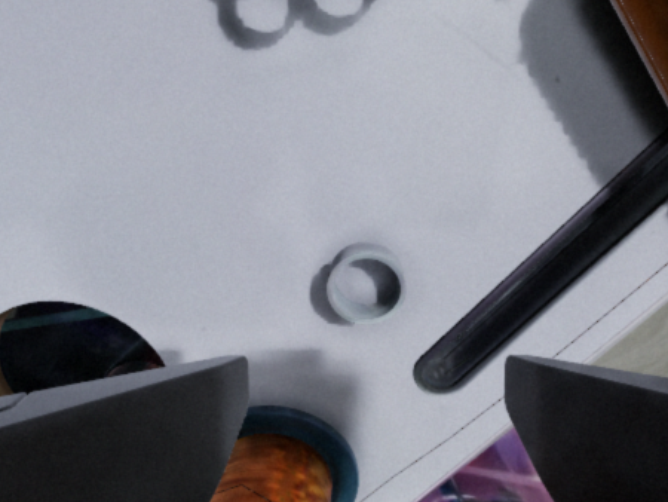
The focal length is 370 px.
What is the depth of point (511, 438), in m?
0.357
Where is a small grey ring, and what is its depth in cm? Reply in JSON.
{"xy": [365, 312], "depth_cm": 13.2}
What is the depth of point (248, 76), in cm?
11.6
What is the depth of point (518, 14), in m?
0.111
